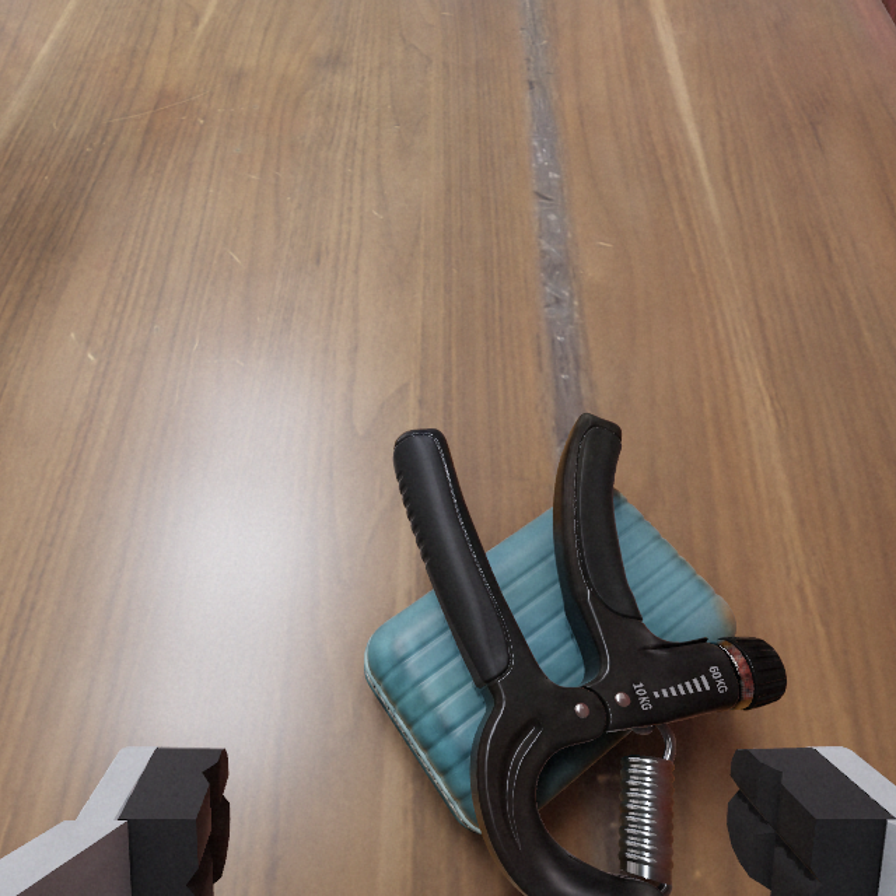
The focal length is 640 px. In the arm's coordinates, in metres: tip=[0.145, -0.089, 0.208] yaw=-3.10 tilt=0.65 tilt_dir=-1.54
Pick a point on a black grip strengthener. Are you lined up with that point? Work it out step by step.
Black grip strengthener: pixel (742, 672)
Spot straight below the gripper: (408, 796)
Error right in the picture ≈ 0.095 m
Error up in the picture ≈ 0.032 m
Picture right, in the arm's axes = (cos(yaw), sin(yaw)) = (cos(-3.10), sin(-3.10)) = (-0.999, -0.042)
Picture up, in the arm's axes = (-sin(yaw), cos(yaw)) = (0.042, -0.999)
Move = error right × picture right + error up × picture up = 0.095 × (-0.999, -0.042) + 0.032 × (0.042, -0.999) = (-0.094, -0.036) m
Target = tip + move = (0.145, -0.089) + (-0.094, -0.036) = (0.051, -0.125) m
Distance to move = √((-0.094)² + (-0.036)²) = 0.101 m
Lined up (within 0.02 m)? 0.101 ≥ 0.02, so no
